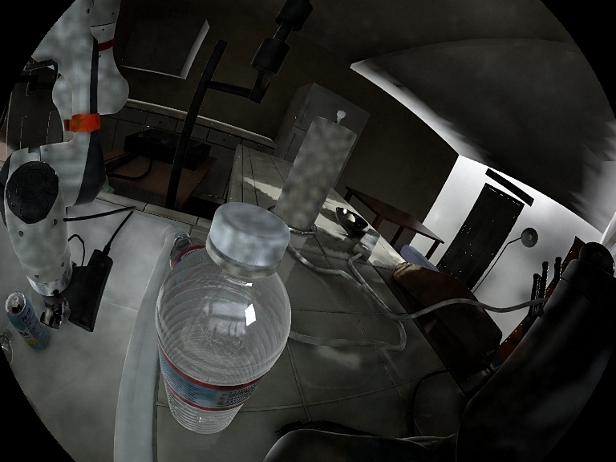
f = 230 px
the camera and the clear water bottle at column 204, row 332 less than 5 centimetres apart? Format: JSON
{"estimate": false}
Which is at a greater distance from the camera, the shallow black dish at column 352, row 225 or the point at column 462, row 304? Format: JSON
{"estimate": "shallow black dish at column 352, row 225"}
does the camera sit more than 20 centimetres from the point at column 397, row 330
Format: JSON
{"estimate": true}
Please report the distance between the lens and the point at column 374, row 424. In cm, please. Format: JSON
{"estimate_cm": 19.1}
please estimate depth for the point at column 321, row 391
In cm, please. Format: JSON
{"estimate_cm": 21.8}
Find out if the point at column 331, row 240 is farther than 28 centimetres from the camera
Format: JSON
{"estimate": true}
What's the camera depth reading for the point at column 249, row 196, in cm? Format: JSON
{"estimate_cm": 66.5}
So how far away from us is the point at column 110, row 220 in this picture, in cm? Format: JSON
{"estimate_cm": 30.8}
